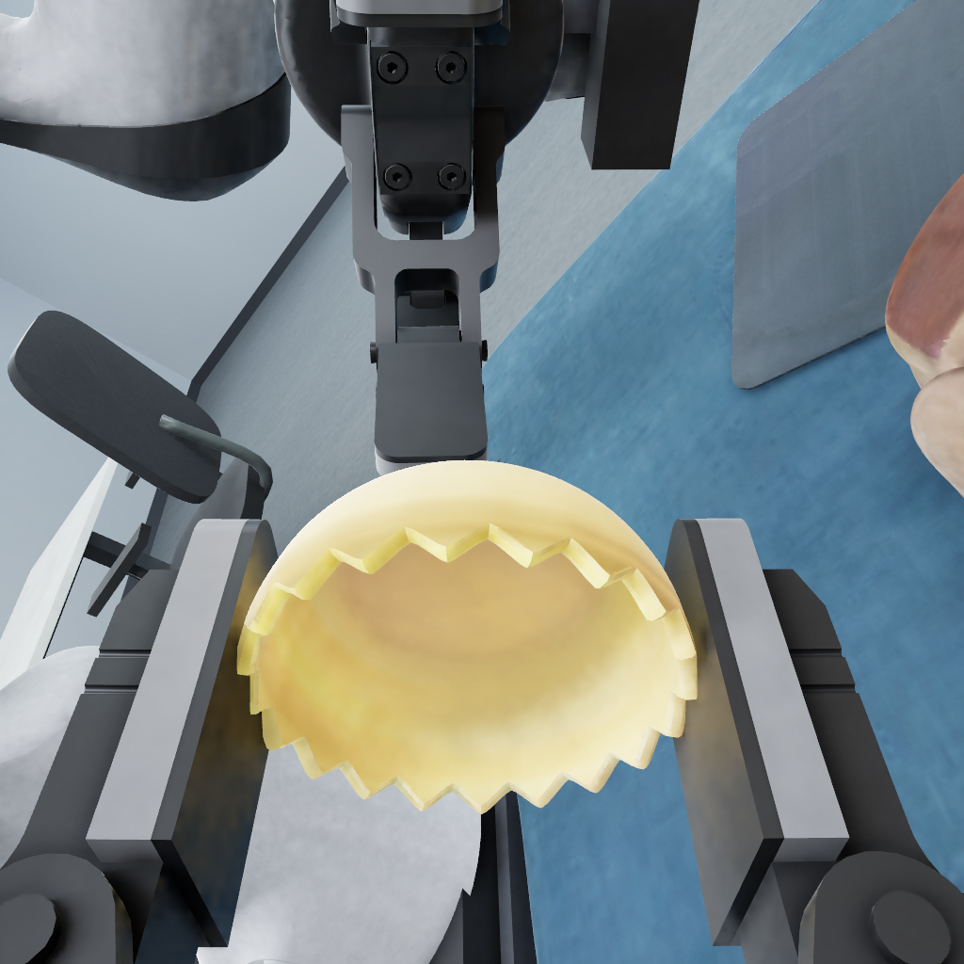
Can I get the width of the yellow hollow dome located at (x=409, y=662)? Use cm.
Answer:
Looks like 4 cm.
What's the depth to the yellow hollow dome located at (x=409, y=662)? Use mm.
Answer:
Close to 109 mm.
